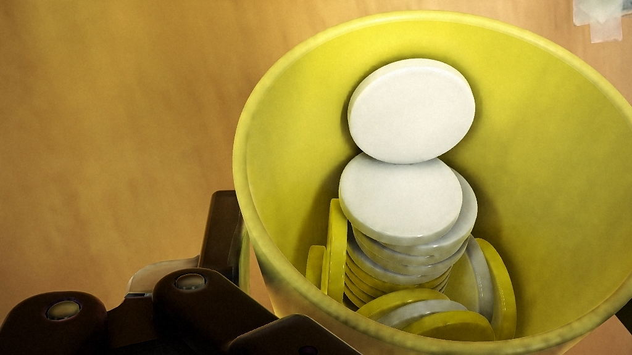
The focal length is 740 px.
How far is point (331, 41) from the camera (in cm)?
15.2
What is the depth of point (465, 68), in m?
0.16
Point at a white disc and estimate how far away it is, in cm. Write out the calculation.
Location: (373, 187)
Opposite edges: (338, 195), (461, 204)
Size in the image = √((461 − 338)² + (204 − 195)²) = 123 px
Real size ≈ 2.8 cm
Distance from the camera = focal length × real size ÷ size in the image = 740 × 2.8 ÷ 123 = 16.8 cm
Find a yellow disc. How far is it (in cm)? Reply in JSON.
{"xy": [508, 323], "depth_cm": 17.6}
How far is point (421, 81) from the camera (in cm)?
15.9
